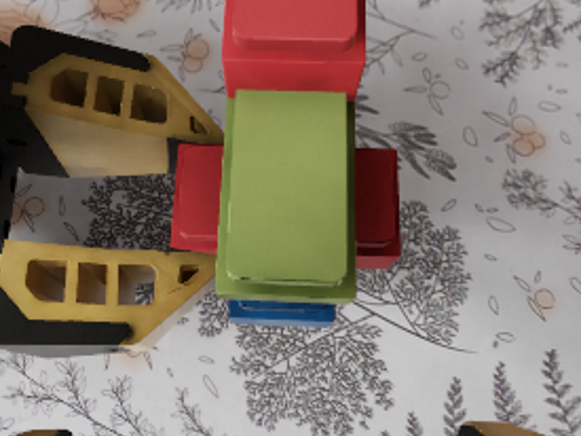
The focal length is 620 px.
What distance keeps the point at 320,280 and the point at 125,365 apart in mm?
130

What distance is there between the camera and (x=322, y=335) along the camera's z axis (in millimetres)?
243

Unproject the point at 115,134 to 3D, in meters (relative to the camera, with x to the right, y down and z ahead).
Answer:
(-0.051, -0.024, 0.175)

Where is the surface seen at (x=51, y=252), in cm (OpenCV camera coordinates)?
(-6.1, 0.9, 15.5)

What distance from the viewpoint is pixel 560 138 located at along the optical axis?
266 millimetres

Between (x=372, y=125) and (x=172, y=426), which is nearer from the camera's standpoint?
(x=172, y=426)

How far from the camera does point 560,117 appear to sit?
0.269 metres

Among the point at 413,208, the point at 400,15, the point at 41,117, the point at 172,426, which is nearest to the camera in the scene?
the point at 41,117

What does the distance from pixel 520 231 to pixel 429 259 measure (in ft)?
0.126

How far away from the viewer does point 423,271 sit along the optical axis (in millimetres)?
250

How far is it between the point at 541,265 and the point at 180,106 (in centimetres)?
15.7

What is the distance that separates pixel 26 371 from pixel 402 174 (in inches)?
6.63

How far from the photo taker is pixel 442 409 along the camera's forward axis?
0.238 m

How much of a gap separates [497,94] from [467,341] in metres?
0.105

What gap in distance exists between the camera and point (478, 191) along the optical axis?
259 mm

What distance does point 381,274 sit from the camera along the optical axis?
250 mm

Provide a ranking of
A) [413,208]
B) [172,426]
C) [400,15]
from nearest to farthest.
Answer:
[172,426], [413,208], [400,15]

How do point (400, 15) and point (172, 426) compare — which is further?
point (400, 15)

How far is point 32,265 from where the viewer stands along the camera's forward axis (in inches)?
6.12

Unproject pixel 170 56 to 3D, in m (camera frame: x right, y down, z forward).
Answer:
(-0.054, -0.073, 0.271)

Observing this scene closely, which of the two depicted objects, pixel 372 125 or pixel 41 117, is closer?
pixel 41 117

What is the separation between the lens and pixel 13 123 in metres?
0.170

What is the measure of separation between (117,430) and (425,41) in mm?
205
